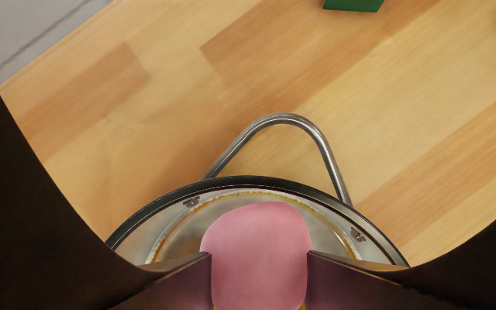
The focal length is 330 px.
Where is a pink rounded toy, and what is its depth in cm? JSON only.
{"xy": [242, 276], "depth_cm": 9.9}
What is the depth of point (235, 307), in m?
0.10
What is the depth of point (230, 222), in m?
0.11
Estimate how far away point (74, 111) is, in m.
0.19
